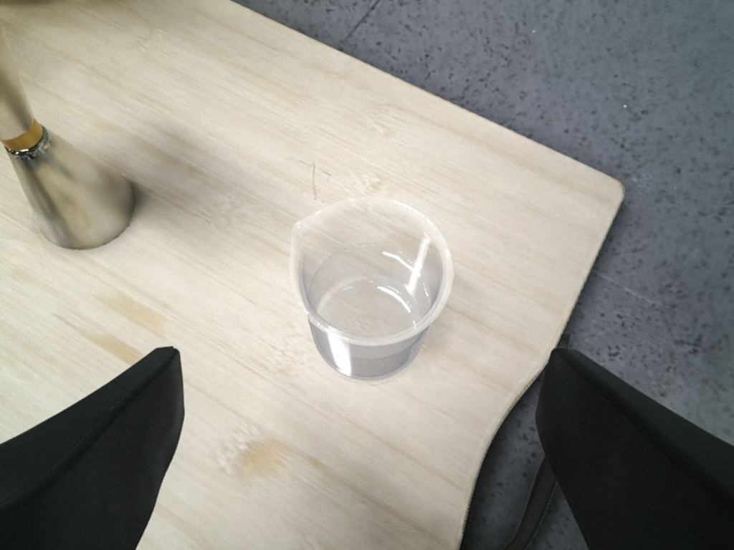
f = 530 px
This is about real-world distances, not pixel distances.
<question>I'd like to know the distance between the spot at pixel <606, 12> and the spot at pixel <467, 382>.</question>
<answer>251 mm</answer>
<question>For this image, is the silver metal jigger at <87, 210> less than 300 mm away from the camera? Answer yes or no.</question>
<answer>yes</answer>
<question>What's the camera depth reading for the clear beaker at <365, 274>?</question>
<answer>186 mm</answer>
